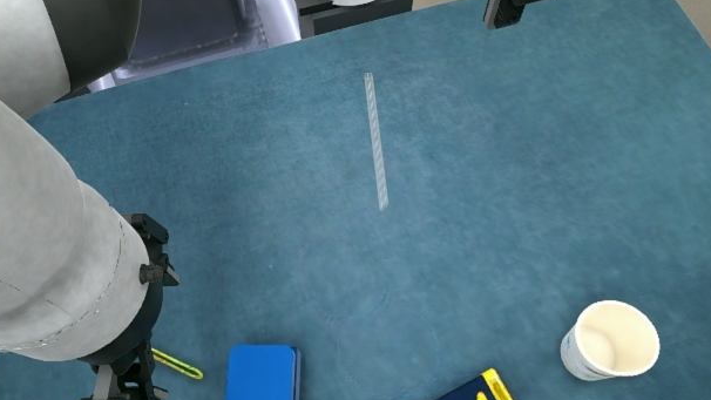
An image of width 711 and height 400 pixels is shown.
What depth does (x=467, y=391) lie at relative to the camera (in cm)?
55.8

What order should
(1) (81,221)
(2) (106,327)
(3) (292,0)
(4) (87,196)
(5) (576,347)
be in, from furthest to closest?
1. (3) (292,0)
2. (5) (576,347)
3. (2) (106,327)
4. (4) (87,196)
5. (1) (81,221)

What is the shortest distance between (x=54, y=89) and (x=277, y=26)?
0.982 m

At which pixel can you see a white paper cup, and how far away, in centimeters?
(596, 337), 59.5 centimeters

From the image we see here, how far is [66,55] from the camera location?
274 millimetres

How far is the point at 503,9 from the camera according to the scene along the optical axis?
357 millimetres

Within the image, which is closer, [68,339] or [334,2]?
[68,339]

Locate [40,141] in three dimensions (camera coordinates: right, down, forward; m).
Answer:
(-0.125, -0.023, 0.235)

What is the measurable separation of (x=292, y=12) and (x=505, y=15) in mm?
940

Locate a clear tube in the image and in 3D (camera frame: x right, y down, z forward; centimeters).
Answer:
(381,176), at (3.0, -2.7, 66.7)

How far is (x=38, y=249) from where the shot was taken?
227mm

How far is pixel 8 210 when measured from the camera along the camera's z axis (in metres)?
0.207

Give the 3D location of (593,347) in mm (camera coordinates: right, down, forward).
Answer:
(240, 150, 591)

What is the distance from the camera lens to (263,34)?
95.7cm

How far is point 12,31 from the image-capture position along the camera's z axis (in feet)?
0.834

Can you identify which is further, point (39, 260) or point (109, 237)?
point (109, 237)

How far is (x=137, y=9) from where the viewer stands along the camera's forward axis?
301mm

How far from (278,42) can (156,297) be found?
36.26 inches

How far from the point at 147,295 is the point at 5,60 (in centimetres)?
15.0
